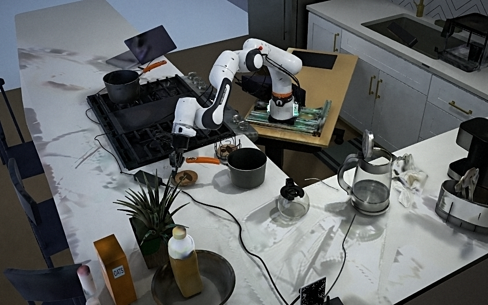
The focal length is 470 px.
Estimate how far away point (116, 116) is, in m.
2.50
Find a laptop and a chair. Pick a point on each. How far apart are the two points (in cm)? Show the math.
Laptop: pixel (160, 42), depth ≈ 314.4 cm
Chair: pixel (49, 233), depth ≈ 220.5 cm
Gap across the image ≈ 115.8 cm
Depth gap = 314.4 − 220.5 = 93.9 cm
Distance = √(gap across the image² + depth gap²) = √(115.8² + 93.9²) = 149.1 cm
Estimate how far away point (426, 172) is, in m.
2.08
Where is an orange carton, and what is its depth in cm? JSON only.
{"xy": [121, 289], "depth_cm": 151.2}
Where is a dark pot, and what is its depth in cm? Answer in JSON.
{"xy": [251, 166], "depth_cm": 213.0}
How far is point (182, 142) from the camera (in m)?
2.08
